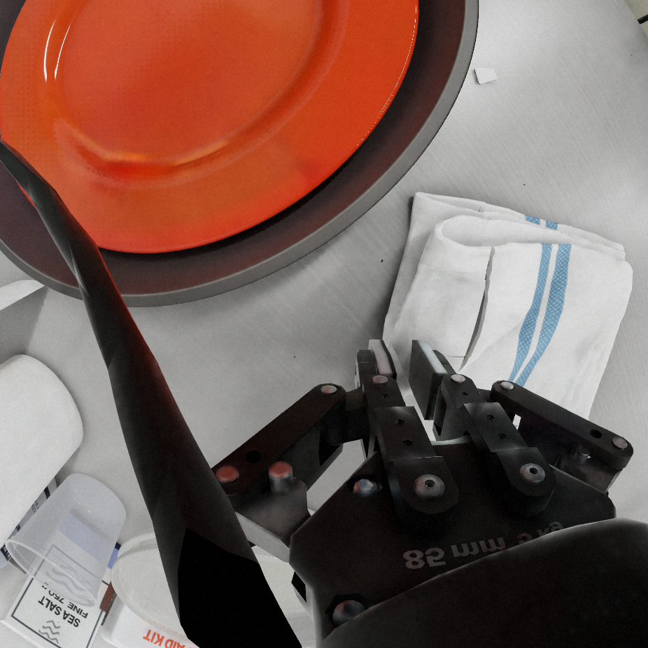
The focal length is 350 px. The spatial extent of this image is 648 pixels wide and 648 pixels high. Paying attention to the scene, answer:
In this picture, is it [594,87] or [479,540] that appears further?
[594,87]

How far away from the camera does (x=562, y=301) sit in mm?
176

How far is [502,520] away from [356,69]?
7.00 inches

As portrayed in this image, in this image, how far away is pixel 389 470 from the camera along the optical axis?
77 mm

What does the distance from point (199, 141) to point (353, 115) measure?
3.11 inches

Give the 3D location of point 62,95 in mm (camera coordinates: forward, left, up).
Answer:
(143, 161, 140)

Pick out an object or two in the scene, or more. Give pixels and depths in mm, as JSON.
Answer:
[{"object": "small clear plastic container", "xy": [68, 530], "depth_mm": 209}]

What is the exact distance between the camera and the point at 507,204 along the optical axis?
18.6 cm

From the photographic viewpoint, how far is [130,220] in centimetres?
16.0

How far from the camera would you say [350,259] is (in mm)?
201

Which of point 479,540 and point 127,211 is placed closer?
point 479,540

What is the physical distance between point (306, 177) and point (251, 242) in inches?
1.67

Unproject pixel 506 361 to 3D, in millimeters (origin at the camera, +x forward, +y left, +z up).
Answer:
(187, -107, -22)

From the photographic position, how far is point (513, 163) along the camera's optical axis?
17.7 centimetres

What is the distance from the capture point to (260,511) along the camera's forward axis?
75 mm

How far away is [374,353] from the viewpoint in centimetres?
14.6

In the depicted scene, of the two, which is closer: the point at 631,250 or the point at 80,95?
the point at 80,95

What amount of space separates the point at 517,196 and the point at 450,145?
52mm
